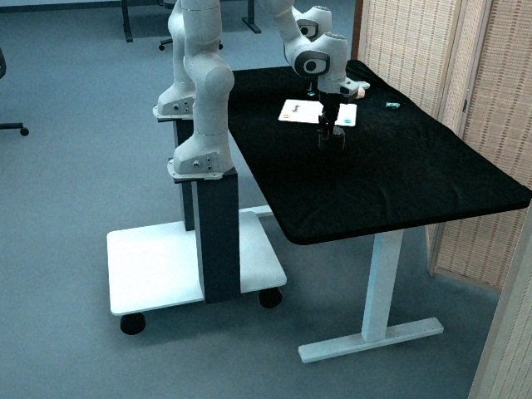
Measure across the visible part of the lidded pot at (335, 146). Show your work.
True size ≈ 8.7 cm
Opposite edges: (319, 141), (343, 141)
Apparent size = 343 - 319 = 24 px
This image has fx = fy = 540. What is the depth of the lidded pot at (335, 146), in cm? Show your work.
Depth = focal length × true size / apparent size = 540 × 8.7 / 24 = 195.8 cm
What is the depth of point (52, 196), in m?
3.032
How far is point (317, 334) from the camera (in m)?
2.156
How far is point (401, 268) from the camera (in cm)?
250.9
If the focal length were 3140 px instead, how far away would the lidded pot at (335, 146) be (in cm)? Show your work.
Depth = focal length × true size / apparent size = 3140 × 8.7 / 24 = 1138.2 cm
